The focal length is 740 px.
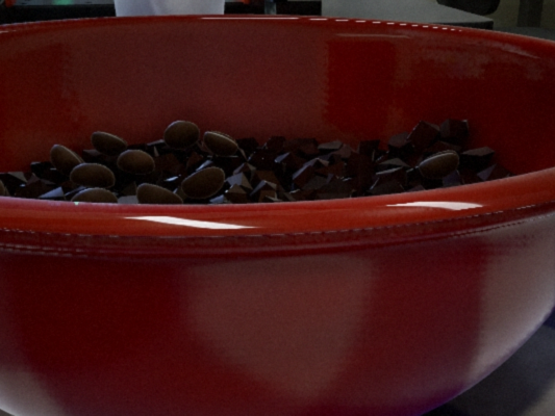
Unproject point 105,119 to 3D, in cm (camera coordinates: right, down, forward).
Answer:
(-4.7, -2.5, 20.5)

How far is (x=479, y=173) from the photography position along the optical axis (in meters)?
0.176

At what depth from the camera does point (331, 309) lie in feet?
0.268

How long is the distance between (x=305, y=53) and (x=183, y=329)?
14.4 cm

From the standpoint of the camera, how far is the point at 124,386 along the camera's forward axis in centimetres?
8.9

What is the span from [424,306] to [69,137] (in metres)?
0.137

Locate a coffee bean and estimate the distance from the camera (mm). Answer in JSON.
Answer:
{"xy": [102, 145], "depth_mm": 190}

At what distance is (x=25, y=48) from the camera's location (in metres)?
0.190

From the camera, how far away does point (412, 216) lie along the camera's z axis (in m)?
0.071

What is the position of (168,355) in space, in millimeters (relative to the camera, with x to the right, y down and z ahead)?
(-12, 17, 84)

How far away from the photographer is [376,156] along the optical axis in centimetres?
19.8

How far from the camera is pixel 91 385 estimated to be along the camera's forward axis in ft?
0.294

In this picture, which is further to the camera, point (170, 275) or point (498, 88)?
point (498, 88)

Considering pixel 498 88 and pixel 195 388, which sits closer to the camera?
pixel 195 388

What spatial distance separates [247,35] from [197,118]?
0.090 feet

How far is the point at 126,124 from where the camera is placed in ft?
0.682

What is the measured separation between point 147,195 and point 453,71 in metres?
0.088

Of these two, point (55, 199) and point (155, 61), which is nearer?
point (55, 199)
